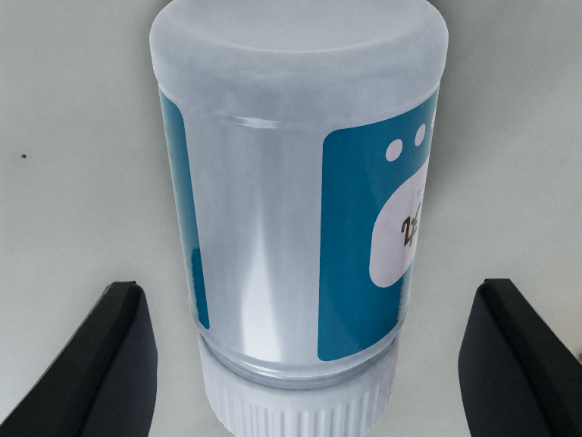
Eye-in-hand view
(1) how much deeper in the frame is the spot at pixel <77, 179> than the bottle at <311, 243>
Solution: approx. 3 cm
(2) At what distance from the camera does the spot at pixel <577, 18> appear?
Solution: approx. 11 cm
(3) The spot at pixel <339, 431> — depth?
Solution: approx. 10 cm
